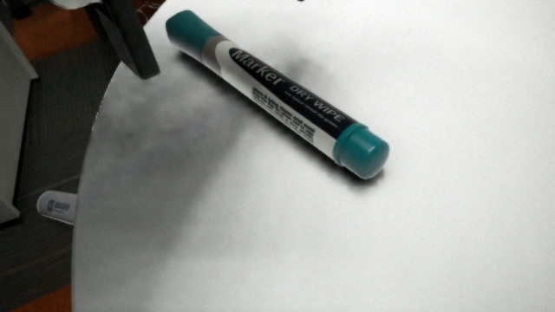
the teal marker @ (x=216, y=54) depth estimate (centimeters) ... 16.8
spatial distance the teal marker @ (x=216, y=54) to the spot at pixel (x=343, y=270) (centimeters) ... 10.6
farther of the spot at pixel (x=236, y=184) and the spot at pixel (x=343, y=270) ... spot at pixel (x=236, y=184)
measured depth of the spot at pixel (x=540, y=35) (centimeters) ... 17.5
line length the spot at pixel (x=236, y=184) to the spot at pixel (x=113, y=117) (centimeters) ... 7.3
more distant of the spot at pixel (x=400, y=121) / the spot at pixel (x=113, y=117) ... spot at pixel (x=113, y=117)
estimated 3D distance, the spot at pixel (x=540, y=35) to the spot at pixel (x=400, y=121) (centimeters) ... 8.7
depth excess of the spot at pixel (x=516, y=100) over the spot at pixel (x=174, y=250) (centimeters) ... 2.7
